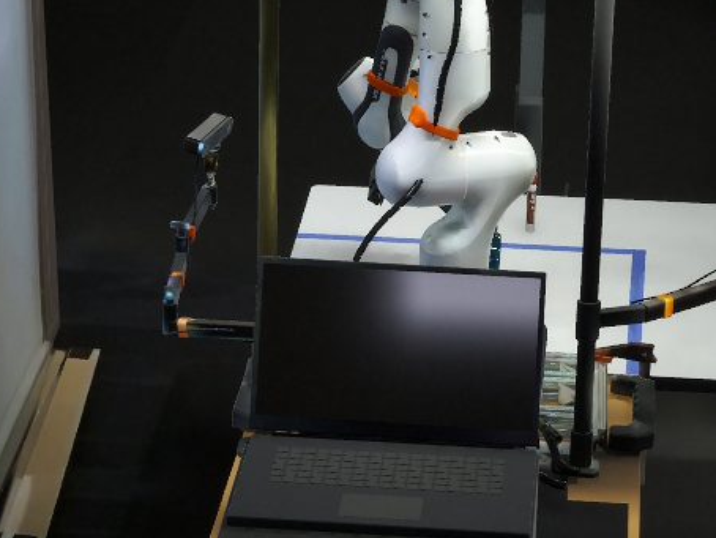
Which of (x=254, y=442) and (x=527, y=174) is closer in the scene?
(x=254, y=442)

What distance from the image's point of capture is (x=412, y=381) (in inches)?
150.67

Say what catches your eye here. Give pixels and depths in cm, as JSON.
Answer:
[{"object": "laptop", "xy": [464, 377], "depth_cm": 382.1}]

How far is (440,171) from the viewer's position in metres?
4.14

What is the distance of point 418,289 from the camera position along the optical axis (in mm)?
3828

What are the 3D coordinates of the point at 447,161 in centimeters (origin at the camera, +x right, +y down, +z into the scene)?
(13.6, -16.4, 413.7)

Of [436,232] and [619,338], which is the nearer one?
[436,232]

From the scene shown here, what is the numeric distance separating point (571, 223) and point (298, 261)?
4.087 feet

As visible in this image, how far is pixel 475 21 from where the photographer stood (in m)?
4.10

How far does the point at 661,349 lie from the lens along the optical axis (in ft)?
14.75

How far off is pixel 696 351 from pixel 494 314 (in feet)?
2.53

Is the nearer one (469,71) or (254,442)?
(254,442)

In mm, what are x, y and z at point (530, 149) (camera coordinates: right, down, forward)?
(268, -186, 4194)

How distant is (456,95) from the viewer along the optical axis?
13.495ft

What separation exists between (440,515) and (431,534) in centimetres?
4.1

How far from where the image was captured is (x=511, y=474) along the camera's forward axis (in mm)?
3748

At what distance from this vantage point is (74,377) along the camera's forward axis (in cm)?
607.9

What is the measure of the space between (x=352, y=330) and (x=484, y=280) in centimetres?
20.1
